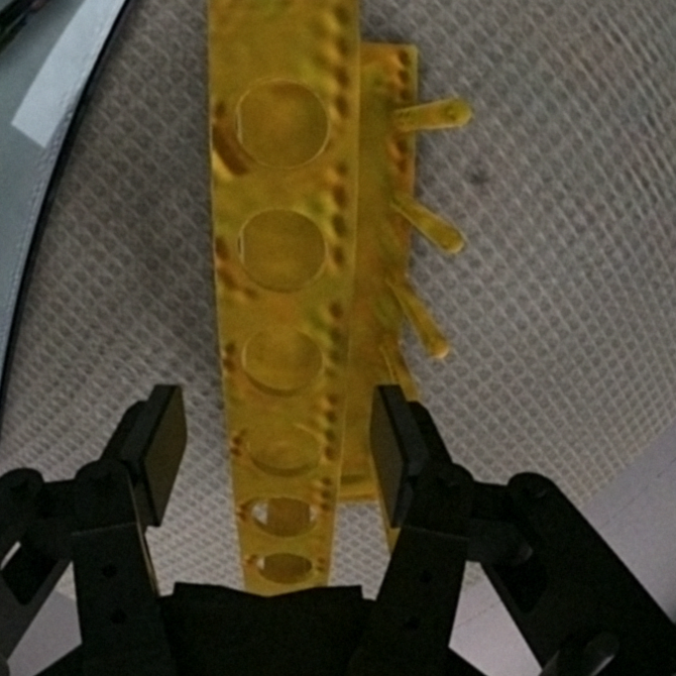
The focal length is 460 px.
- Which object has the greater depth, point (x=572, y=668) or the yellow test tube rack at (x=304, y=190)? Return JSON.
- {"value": "yellow test tube rack at (x=304, y=190)"}
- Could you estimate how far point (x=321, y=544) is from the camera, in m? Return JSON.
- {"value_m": 0.161}
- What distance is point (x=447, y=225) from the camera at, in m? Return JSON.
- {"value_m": 0.124}
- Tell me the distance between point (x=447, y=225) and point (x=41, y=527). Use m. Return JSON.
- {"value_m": 0.126}
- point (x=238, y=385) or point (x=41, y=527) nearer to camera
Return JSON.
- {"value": "point (x=41, y=527)"}
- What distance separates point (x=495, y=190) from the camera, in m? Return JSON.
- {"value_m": 0.198}
